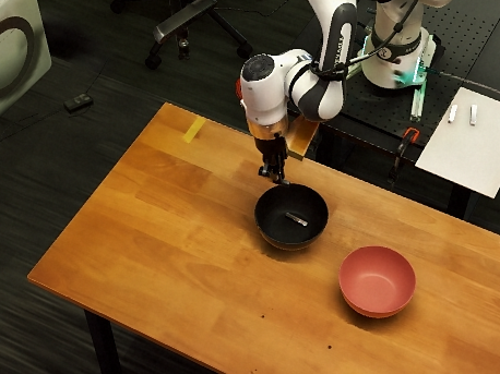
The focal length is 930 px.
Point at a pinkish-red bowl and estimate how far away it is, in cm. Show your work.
Position in the image: (362, 273)
Edge pixels: (349, 253), (403, 307)
Apparent size = √((403 − 349)² + (307 − 253)²) = 76 px
Real size ≈ 17.5 cm
Depth = focal length × real size ÷ apparent size = 930 × 17.5 ÷ 76 = 214.1 cm
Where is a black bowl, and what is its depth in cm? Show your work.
Position in the image: (281, 201)
Edge pixels: (254, 216), (328, 216)
Apparent size = 328 − 254 = 74 px
Real size ≈ 17.2 cm
Depth = focal length × real size ÷ apparent size = 930 × 17.2 ÷ 74 = 216.2 cm
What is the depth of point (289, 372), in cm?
195.8
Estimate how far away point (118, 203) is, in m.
2.242
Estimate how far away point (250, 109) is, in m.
1.934
